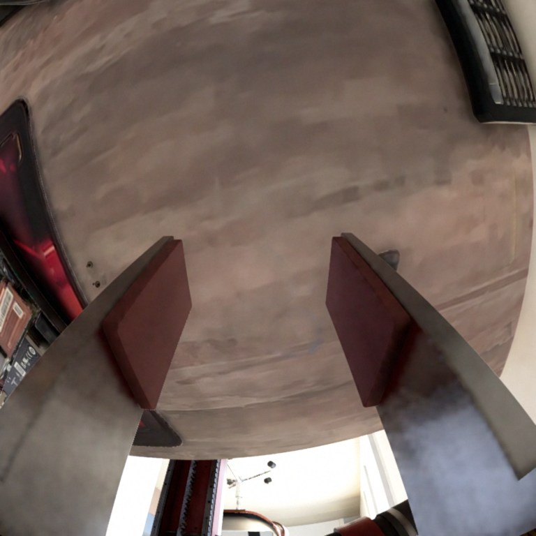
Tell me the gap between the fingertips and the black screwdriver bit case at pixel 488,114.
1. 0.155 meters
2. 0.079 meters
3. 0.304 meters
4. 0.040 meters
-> 1.
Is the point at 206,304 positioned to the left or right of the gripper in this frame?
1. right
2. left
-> 2.
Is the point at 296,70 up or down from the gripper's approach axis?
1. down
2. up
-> 2.
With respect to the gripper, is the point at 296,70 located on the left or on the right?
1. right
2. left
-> 1.
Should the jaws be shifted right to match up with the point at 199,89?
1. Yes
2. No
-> 2.
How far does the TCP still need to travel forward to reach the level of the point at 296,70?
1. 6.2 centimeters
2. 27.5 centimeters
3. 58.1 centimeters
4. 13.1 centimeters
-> 1.
